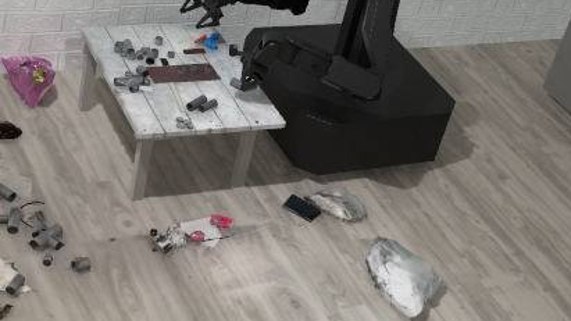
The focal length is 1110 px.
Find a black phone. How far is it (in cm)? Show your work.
Location: (295, 203)
Edges: (287, 200), (316, 217)
Size in pixels = √((316 - 287)² + (217 - 200)²) = 34 px
Real size ≈ 11.4 cm
Distance from the camera = focal length × real size / size in pixels = 1110 × 11.4 / 34 = 372.2 cm
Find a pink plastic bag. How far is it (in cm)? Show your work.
Location: (29, 89)
Edges: (11, 85), (51, 65)
Size in pixels = √((51 - 11)² + (85 - 65)²) = 45 px
Real size ≈ 15.0 cm
Distance from the camera = focal length × real size / size in pixels = 1110 × 15.0 / 45 = 370.0 cm
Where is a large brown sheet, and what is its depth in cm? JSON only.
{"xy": [170, 74], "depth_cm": 352.4}
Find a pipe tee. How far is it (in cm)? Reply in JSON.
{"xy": [43, 241], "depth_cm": 315.3}
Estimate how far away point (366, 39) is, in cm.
344.3
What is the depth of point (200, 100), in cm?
340.1
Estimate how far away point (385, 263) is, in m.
3.361
